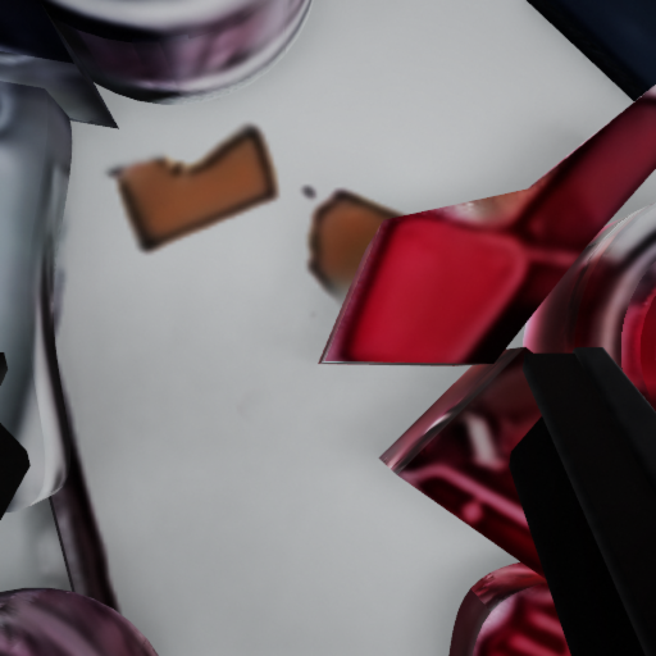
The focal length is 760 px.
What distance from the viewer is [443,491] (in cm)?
21.6

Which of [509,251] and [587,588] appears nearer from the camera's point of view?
[587,588]

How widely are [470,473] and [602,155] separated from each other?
0.323 feet

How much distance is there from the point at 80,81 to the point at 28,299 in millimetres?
66

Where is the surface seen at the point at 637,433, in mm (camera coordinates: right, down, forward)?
(39, 13, 95)

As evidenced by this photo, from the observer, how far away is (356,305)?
0.212 m

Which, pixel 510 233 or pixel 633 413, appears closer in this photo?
pixel 633 413

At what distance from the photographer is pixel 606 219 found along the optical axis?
0.711 feet

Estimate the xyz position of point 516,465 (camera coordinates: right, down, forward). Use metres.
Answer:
(0.030, 0.022, 0.120)

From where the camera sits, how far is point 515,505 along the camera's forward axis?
0.217 meters

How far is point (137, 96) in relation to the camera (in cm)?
26.0

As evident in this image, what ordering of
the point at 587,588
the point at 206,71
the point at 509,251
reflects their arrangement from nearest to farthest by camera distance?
the point at 587,588 → the point at 509,251 → the point at 206,71

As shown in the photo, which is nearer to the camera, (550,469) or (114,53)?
(550,469)

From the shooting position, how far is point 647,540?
80 millimetres

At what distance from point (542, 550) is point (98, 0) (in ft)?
0.624

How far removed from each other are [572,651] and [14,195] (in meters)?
0.202

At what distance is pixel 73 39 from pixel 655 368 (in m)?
0.194

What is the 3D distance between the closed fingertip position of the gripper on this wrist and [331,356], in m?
0.078

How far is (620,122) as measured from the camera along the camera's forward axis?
0.718 feet

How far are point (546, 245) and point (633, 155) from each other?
1.45 inches

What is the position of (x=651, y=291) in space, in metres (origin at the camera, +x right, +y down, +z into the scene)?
(0.094, -0.011, 0.221)

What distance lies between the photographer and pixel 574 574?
0.317 feet

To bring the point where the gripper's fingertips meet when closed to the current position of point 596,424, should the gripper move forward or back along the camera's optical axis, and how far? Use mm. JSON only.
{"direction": "back", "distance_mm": 34}

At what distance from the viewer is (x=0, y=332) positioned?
8.96 inches

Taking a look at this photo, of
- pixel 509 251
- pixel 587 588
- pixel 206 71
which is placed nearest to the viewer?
pixel 587 588

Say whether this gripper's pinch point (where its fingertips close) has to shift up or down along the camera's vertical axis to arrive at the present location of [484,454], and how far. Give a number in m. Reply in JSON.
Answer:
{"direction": "down", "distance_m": 0.030}

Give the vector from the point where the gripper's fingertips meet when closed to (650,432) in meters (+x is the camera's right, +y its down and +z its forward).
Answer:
(0.050, 0.007, -0.037)
